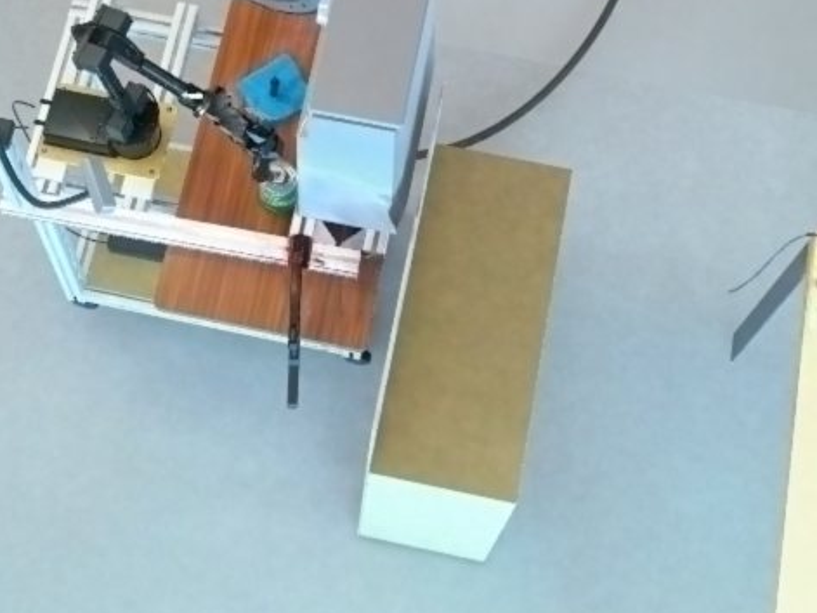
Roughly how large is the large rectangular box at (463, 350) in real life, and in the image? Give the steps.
Physical span ≈ 79.6 cm
Endpoints: (430, 550), (496, 154)
Apparent span = sqrt((496 - 430)^2 + (550 - 154)^2) = 401 px
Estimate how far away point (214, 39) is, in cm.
304.0
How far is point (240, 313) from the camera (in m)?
2.825
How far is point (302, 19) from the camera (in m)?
3.031
